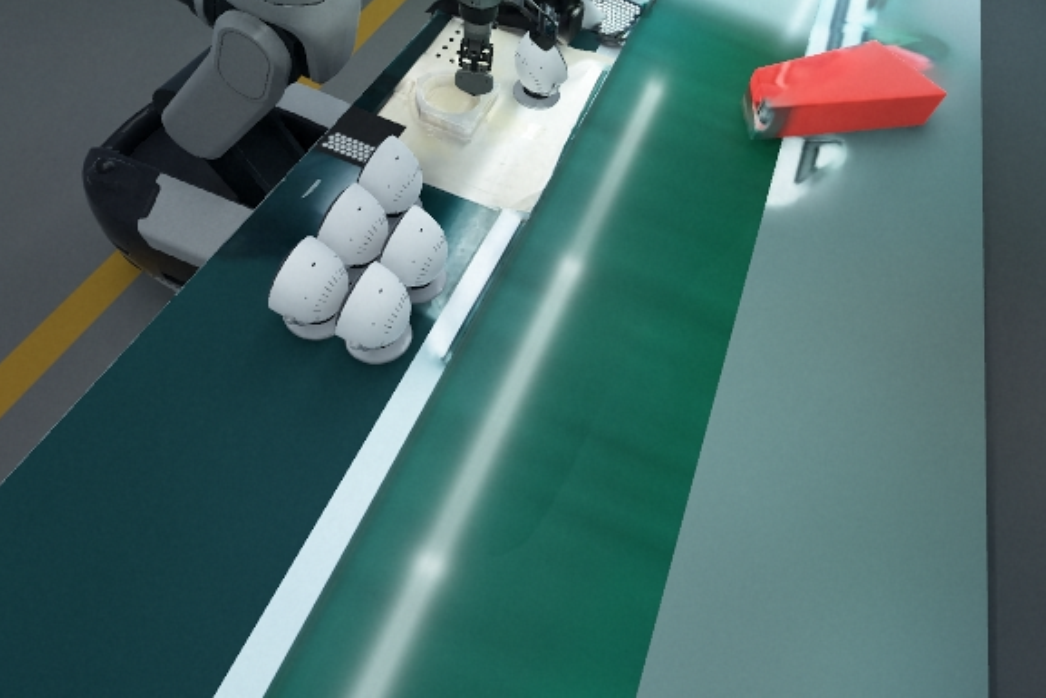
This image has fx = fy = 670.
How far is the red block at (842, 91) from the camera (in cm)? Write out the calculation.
Real size ≈ 19.1 cm
Endpoints: (838, 49), (846, 131)
Apparent size = sqrt((846 - 838)^2 + (131 - 49)^2) = 82 px
Distance = focal length * real size / apparent size = 670 * 19.1 / 82 = 156.1 cm
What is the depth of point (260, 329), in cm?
97.7
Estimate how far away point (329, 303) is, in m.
0.93
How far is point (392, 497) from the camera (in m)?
0.89
